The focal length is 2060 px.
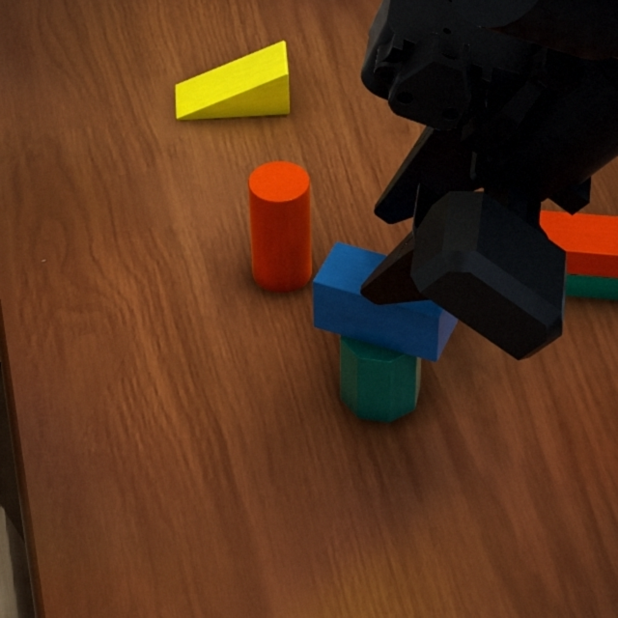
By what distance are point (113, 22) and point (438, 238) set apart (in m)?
0.434

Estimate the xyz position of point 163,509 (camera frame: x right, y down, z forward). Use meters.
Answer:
(-0.064, 0.088, 0.908)

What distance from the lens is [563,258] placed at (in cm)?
80.1

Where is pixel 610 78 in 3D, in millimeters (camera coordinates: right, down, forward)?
(114, -87, 778)

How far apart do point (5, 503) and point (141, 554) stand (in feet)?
0.345

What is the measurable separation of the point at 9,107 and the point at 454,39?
15.04 inches

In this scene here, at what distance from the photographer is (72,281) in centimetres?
101.1

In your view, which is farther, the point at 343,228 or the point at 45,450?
the point at 343,228

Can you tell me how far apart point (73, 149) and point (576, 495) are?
1.113ft

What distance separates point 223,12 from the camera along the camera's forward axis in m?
1.162

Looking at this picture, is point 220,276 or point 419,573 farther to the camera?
point 220,276

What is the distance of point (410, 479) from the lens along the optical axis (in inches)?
36.15

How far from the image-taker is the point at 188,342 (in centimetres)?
98.0

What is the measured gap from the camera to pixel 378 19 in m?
0.811

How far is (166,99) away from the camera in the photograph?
3.636ft

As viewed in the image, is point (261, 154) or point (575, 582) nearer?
point (575, 582)

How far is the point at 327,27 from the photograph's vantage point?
3.775 feet
